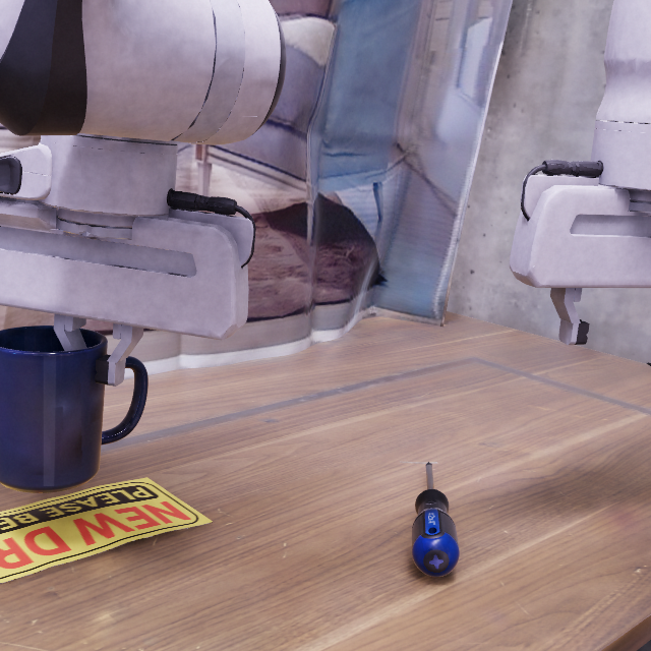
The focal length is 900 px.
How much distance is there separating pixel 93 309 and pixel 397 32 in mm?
859

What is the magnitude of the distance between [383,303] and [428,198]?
0.191m

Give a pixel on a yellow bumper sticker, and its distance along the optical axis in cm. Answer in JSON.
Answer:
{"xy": [83, 528], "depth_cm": 67.0}

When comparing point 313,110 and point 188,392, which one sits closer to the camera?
point 188,392

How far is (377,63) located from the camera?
1280mm

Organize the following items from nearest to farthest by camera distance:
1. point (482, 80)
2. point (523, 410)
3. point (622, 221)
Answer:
1. point (622, 221)
2. point (523, 410)
3. point (482, 80)

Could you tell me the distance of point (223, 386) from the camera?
1054mm

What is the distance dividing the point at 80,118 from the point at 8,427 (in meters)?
0.248

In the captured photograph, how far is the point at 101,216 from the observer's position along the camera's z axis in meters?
0.569

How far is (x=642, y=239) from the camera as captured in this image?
663 mm

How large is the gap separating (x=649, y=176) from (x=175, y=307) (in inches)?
13.47

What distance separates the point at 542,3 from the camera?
1409 millimetres

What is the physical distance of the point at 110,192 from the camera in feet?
1.821

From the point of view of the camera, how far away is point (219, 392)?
40.55 inches

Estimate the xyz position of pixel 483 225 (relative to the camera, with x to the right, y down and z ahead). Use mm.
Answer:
(268, -170, 1519)

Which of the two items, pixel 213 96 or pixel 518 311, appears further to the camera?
pixel 518 311

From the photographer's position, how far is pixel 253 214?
1103 millimetres

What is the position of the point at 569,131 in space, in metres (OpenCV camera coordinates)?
(0.379, -0.302, 1.394)
